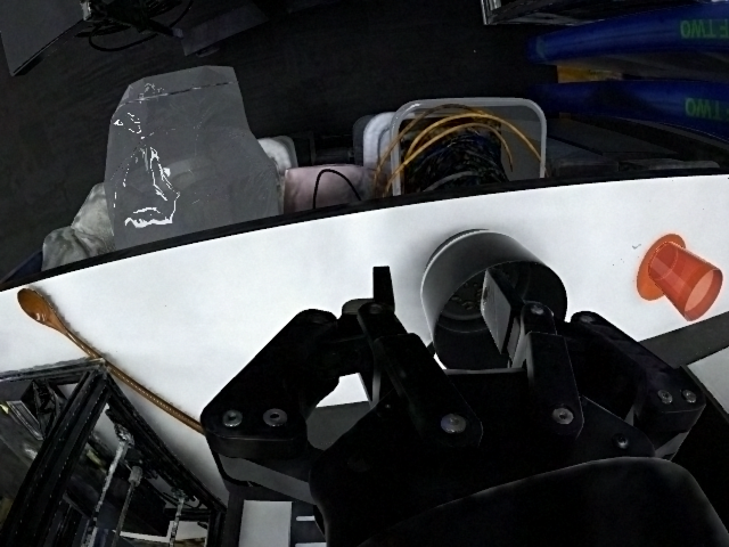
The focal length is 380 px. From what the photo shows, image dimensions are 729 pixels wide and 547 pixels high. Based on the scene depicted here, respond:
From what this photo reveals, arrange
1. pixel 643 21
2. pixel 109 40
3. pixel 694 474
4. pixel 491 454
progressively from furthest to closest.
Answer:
pixel 109 40 > pixel 643 21 > pixel 694 474 > pixel 491 454

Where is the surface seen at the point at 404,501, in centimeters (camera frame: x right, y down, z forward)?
(0.7, 4.2, 6.1)

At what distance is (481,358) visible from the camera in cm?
35.7

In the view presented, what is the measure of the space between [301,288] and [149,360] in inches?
8.86

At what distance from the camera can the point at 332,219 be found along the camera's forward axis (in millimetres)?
341

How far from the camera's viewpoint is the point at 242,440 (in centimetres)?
7.3

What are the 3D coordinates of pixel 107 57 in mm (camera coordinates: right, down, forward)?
(-853, -716, 906)

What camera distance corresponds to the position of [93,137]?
102.9 centimetres

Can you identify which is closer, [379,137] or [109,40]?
[379,137]

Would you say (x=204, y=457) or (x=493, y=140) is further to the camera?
(x=493, y=140)

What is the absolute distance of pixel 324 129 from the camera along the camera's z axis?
1.117 m

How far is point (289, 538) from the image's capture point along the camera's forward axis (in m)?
0.307

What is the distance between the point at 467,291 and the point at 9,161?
172.8 centimetres

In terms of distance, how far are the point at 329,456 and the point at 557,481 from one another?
4.8 centimetres

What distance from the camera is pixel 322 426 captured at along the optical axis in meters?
0.430

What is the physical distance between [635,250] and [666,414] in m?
0.408

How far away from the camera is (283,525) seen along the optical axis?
0.315 meters
